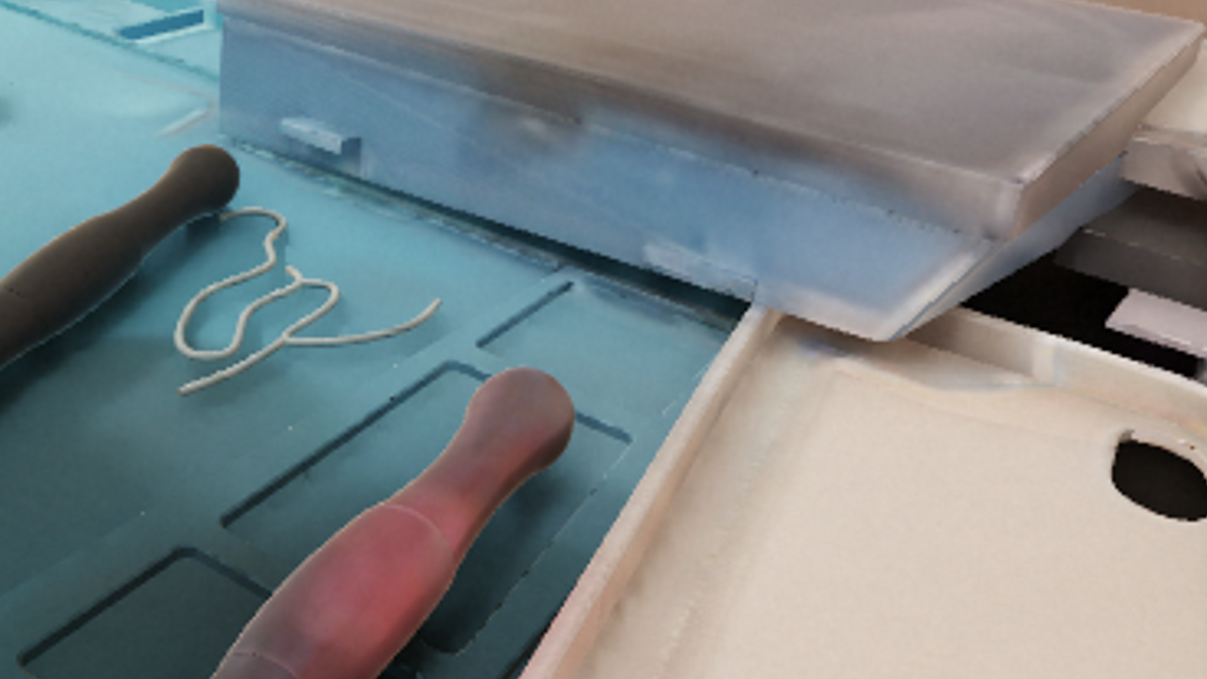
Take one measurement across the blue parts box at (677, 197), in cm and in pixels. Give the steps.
Real span ≈ 17.4 cm
Edges: (217, 128), (1043, 252)
Span in pixels = √((1043 − 217)² + (252 − 128)²) = 835 px
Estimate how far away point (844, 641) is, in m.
0.16
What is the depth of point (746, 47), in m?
0.26
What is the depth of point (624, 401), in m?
0.21
